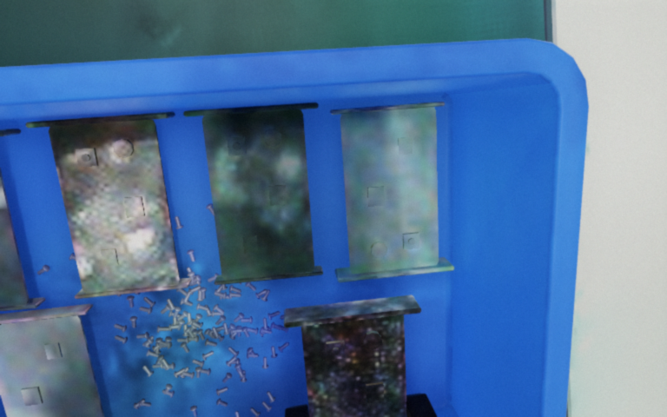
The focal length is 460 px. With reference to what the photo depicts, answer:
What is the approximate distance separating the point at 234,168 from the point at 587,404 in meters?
0.185

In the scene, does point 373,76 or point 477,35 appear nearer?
point 373,76

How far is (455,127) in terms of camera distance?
170 millimetres

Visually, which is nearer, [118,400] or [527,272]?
[527,272]

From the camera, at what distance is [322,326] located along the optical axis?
15.2 cm

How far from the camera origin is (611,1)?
0.542 ft

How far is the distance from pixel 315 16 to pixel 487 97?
0.067 metres

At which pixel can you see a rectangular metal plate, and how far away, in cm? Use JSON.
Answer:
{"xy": [388, 142], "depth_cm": 16.5}

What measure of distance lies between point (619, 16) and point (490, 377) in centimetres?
13.7

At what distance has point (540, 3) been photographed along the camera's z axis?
16.9 centimetres

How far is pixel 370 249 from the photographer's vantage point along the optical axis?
0.174m

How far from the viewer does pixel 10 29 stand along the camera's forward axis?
15.5 centimetres

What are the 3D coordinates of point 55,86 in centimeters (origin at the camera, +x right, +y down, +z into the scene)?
(-5.9, -2.6, 9.8)

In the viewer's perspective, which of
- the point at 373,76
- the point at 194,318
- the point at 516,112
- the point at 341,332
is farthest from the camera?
the point at 194,318

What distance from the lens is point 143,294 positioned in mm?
179

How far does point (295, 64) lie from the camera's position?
0.102 metres

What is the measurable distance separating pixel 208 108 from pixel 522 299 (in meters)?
0.120

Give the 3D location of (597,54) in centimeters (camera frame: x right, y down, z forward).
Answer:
(9.6, -5.6, 16.9)
